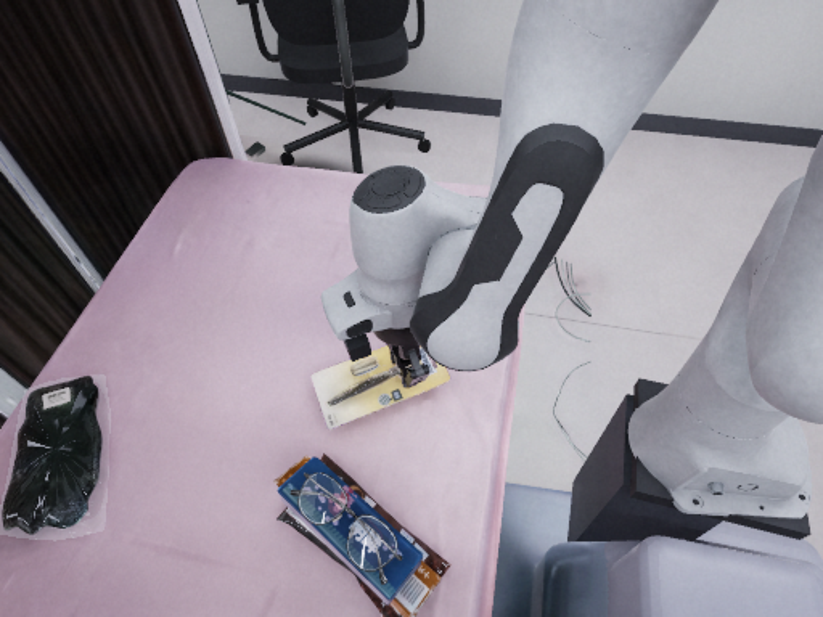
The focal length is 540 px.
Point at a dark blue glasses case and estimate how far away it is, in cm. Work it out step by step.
Pixel: (339, 532)
Endpoints: (294, 472), (407, 581)
Span in the image = √((407 - 294)² + (581 - 472)²) = 157 px
Real span ≈ 16.5 cm
Distance = focal length × real span / span in the image = 540 × 16.5 / 157 = 56.8 cm
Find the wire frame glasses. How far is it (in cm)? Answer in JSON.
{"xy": [322, 506], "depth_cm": 56.5}
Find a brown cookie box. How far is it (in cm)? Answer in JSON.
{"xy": [409, 596], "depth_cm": 56.3}
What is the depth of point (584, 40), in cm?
31.8
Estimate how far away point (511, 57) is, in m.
0.365
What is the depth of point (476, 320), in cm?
45.0
